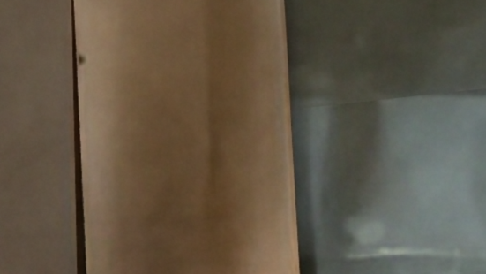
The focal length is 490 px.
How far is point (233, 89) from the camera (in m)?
0.157
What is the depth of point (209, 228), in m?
0.157
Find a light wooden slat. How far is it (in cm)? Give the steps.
Pixel: (175, 133)
Endpoints: (83, 219), (296, 207)
Span in pixels = √((296 - 83)² + (219 - 207)²) = 213 px
Real span ≈ 6.9 cm
Distance = focal length × real span / span in pixels = 490 × 6.9 / 213 = 15.9 cm
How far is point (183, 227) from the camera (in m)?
0.158
